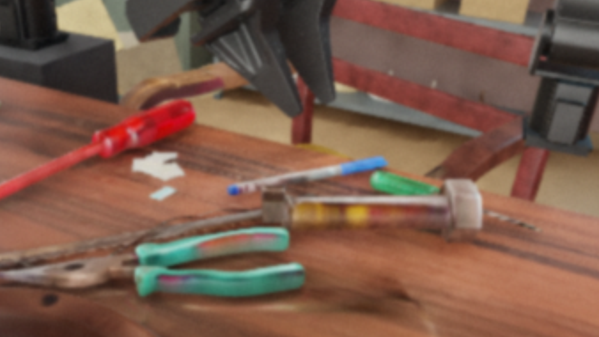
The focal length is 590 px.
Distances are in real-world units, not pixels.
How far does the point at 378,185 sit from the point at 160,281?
0.192 meters

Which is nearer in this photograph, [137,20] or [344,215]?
[137,20]

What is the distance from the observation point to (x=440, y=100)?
102.7 centimetres

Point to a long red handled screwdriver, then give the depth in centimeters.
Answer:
[183, 112], 51.6 centimeters

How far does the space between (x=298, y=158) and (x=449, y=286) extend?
0.624 feet

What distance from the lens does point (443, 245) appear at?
1.271 feet

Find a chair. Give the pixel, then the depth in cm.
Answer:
(479,149), 74.4 cm

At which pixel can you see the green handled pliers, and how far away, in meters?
[213,245], 0.348 meters

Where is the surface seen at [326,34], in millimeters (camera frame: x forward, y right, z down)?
(411, 19, -92)

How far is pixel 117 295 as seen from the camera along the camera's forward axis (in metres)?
0.317

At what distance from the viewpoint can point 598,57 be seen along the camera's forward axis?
0.509 metres

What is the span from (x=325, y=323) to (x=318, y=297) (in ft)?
0.074

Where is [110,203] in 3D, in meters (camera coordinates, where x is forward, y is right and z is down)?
(0.404, -0.128, 0.024)

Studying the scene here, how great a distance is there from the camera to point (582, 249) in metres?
0.397

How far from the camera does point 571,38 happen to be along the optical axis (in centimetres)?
50.7

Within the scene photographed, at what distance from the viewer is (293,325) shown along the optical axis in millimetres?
305

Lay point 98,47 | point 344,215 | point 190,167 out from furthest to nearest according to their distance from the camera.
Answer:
point 98,47 > point 190,167 > point 344,215

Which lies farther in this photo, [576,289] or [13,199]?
[13,199]

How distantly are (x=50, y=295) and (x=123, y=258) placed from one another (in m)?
0.094

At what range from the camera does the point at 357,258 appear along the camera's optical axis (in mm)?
366

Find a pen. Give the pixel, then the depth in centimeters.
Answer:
(256, 187), 42.9 centimeters
